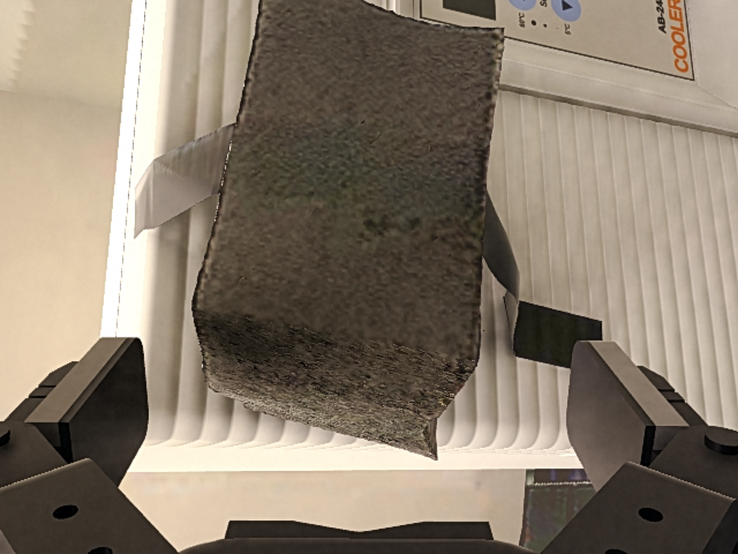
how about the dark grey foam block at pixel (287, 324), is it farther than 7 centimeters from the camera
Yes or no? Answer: yes
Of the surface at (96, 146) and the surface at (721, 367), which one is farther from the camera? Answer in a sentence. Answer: The surface at (96, 146) is deeper.
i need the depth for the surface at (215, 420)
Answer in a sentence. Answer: That's 20.6 centimeters.
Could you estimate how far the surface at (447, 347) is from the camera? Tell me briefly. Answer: Estimated at 15.3 centimeters.
